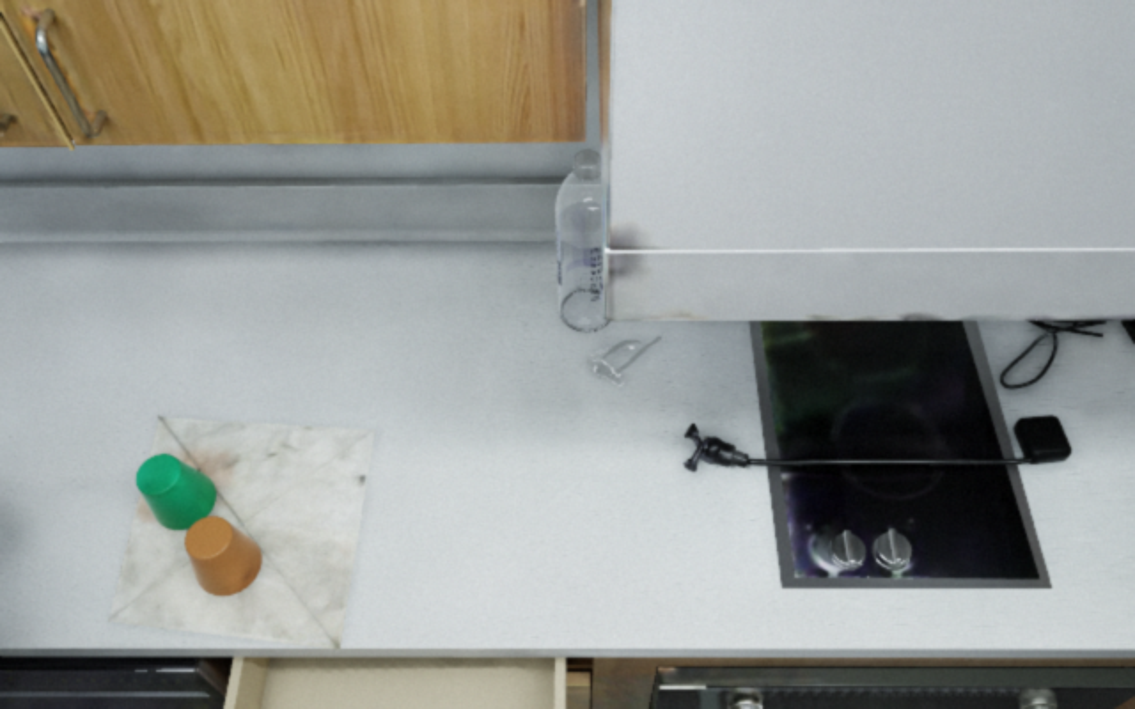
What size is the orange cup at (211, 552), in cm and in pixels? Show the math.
Actual size ~ 9.6 cm
Edges: (186, 534), (251, 581)
Size in the image = sqrt((251 - 186)**2 + (581 - 534)**2) = 80 px
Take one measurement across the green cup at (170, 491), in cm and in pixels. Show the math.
Actual size ~ 7.1 cm
Edges: (149, 505), (201, 472)
Size in the image = sqrt((201 - 149)**2 + (505 - 472)**2) = 62 px
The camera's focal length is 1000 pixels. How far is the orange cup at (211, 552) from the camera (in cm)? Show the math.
Depth = focal length * actual size / size in the image = 1000 * 9.6 / 80 = 120.0 cm
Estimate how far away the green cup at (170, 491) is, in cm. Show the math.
Depth = focal length * actual size / size in the image = 1000 * 7.1 / 62 = 114.5 cm
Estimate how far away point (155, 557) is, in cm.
118.7
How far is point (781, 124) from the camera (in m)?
0.555
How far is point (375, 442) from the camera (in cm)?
127.6
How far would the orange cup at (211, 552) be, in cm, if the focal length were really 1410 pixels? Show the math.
Depth = focal length * actual size / size in the image = 1410 * 9.6 / 80 = 169.2 cm
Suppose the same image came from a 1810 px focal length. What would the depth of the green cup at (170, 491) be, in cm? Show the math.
Depth = focal length * actual size / size in the image = 1810 * 7.1 / 62 = 207.3 cm
